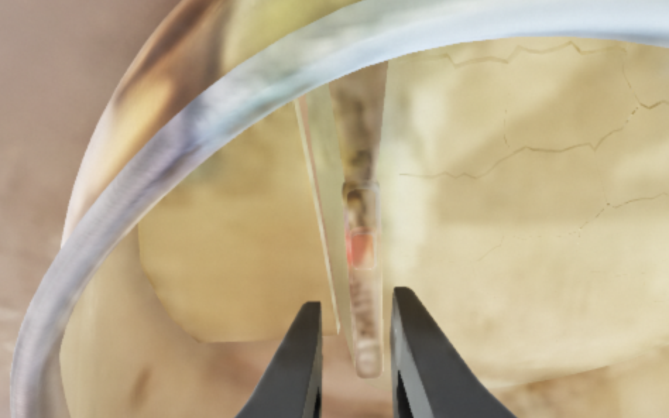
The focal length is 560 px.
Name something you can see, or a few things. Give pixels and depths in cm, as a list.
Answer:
- long thin utensil (363, 109): 10.7 cm

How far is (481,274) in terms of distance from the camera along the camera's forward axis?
132 millimetres

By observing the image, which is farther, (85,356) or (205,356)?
(205,356)

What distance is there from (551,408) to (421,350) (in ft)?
0.38

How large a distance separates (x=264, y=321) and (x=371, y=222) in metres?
0.05

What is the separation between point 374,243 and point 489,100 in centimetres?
4.1

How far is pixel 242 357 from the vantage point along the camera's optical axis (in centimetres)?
16.8

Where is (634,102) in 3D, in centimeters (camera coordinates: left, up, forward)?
(-5.4, 1.9, 10.1)

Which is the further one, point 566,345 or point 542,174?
point 566,345

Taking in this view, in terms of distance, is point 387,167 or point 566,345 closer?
point 387,167

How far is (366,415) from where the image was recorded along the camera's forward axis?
0.603 ft

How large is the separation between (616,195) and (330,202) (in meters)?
0.06

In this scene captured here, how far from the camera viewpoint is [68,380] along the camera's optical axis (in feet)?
0.31

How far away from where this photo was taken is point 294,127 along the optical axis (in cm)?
11.0

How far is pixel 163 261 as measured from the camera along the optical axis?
0.443 ft

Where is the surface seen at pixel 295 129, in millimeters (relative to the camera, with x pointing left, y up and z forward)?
(7, 15, 110)

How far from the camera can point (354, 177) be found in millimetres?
118

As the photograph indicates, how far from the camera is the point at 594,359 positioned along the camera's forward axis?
0.16 m
